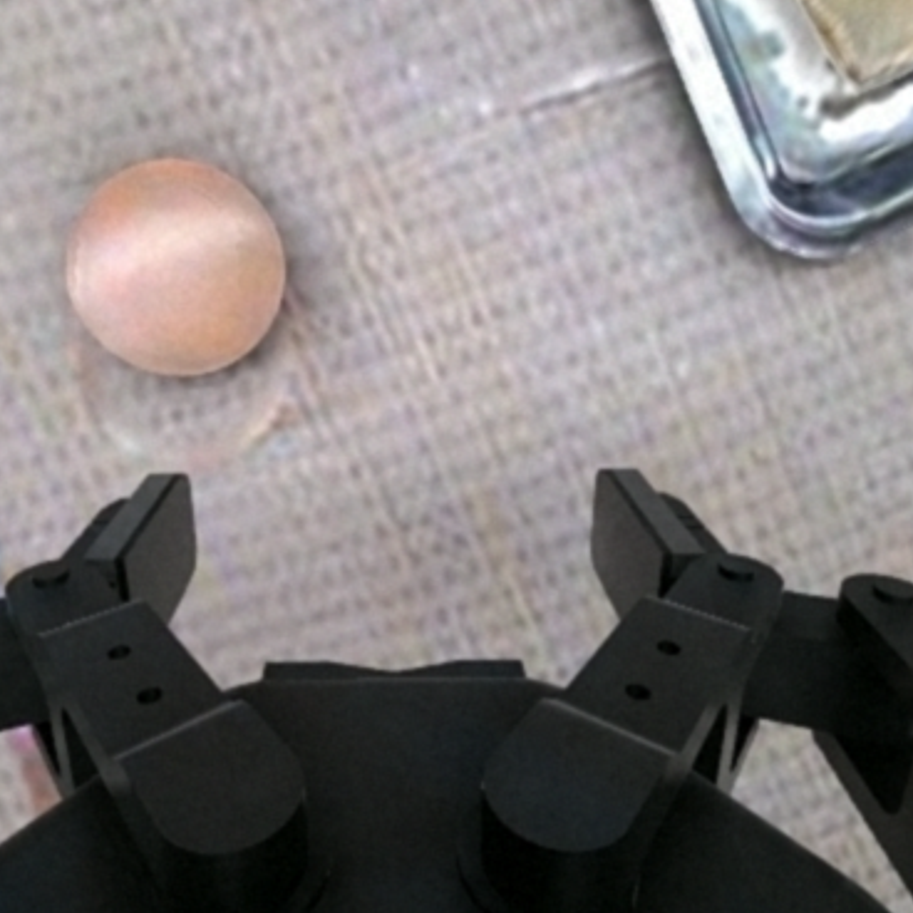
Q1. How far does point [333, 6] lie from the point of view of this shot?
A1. The camera is separated from point [333, 6] by 0.23 m.

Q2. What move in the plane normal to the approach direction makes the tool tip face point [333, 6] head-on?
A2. Lining the jaws up with point [333, 6] requires a translation of 0.02 m left and 0.11 m up.

